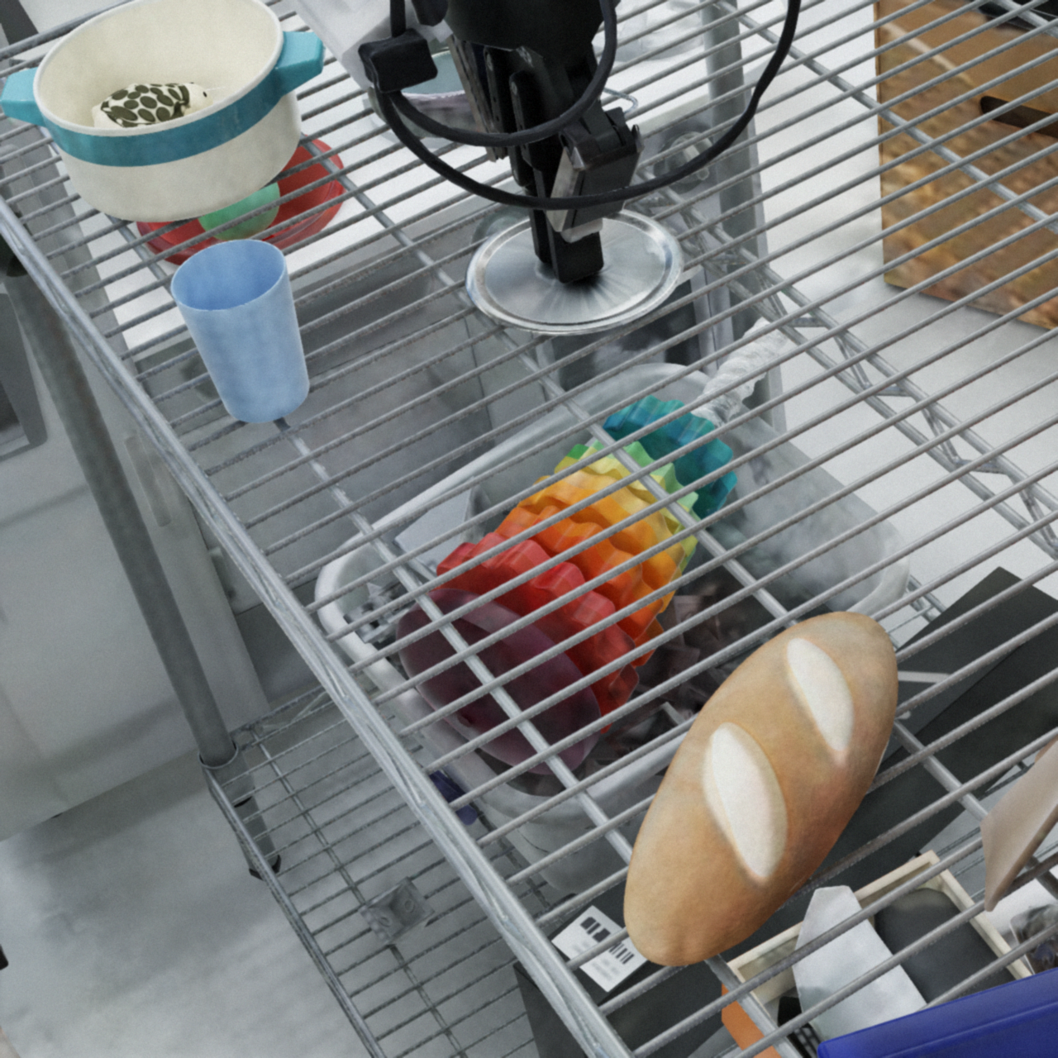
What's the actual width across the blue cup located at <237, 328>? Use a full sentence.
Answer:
To fit around the blue cup located at <237, 328>, the fingers should spread 44 mm.
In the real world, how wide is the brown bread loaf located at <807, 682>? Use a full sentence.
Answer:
The brown bread loaf located at <807, 682> measures 58 mm across.
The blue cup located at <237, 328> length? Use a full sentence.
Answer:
The overall length of the blue cup located at <237, 328> works out to 77 mm.
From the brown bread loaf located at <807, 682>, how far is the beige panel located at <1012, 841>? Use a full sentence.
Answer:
Going straight from the brown bread loaf located at <807, 682> to the beige panel located at <1012, 841> covers 81 mm.
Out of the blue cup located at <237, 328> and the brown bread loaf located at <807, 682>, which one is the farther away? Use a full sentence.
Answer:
As for the blue cup located at <237, 328> and the brown bread loaf located at <807, 682>, the farther away is the blue cup.
